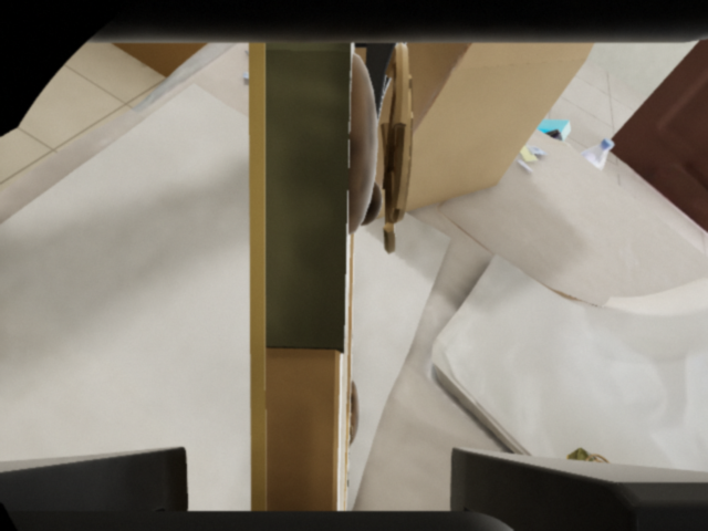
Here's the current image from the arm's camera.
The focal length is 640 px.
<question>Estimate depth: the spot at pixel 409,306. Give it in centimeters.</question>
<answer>Approx. 68.3cm.</answer>
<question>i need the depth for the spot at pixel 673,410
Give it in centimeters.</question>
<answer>Approx. 66.5cm.</answer>
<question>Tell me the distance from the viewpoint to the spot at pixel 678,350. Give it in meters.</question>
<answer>Approx. 0.704m.</answer>
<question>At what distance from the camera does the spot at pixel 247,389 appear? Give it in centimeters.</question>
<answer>Approx. 53.4cm.</answer>
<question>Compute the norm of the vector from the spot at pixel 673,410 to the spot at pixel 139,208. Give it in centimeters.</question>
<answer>Approx. 57.7cm.</answer>
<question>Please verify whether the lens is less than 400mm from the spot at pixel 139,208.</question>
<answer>No.</answer>
